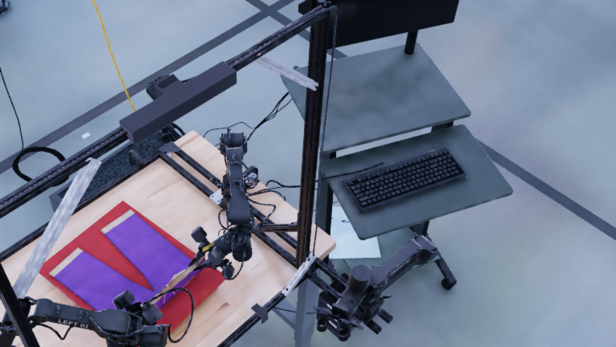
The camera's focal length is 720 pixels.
what is distance of the board at pixel [95, 243] to the camera
(Unit: meters) -> about 2.34 m
How much distance lies between the surface at [266, 301] and the keyboard at pixel [395, 185], point to point, in meters? -> about 0.63 m
Figure out whether the surface at [449, 290] or the keyboard at pixel [395, 185] is nearer the camera. -> the keyboard at pixel [395, 185]
I'd like the distance from the camera to the surface at [443, 115]. (Unit: meters) -> about 2.73 m
What distance is the surface at [1, 314] from the camera at, in meters? -> about 2.24 m
Say whether the surface at [147, 285] sits closer to the lens than the surface at [172, 154] does. -> yes
the surface at [266, 301] further from lens than the surface at [196, 138] -> no
